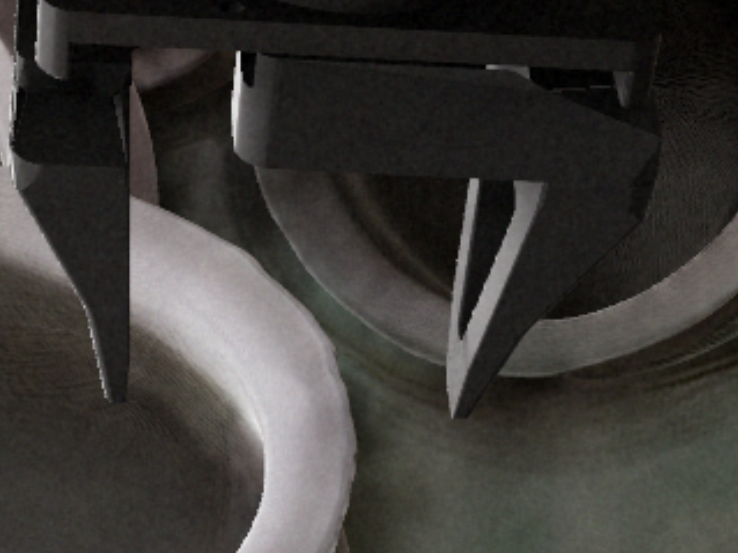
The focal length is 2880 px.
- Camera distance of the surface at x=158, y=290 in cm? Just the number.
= 59.4
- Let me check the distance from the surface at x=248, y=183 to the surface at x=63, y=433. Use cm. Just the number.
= 31.1
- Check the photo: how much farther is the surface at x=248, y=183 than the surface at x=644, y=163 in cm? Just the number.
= 47.0
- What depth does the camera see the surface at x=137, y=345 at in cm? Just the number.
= 61.0
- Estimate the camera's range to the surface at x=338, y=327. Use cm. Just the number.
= 91.7
